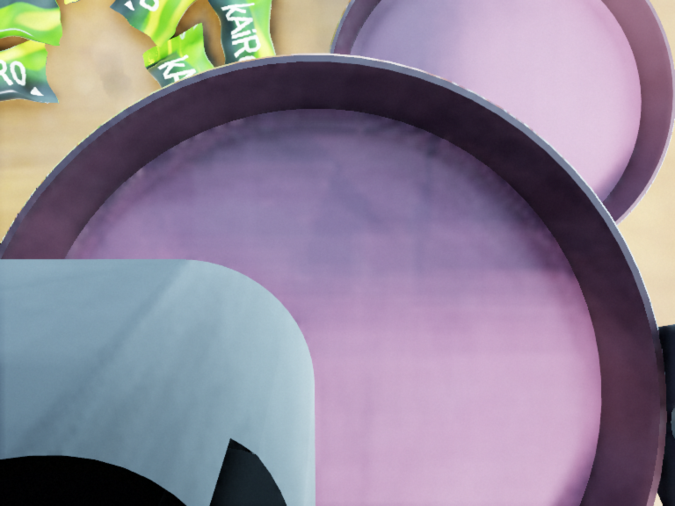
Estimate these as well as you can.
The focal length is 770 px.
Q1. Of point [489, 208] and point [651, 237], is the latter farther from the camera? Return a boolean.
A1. true

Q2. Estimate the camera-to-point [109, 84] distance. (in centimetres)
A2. about 30.3 cm

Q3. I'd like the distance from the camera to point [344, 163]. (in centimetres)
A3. about 11.5 cm

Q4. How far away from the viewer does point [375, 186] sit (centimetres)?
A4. about 11.5 cm

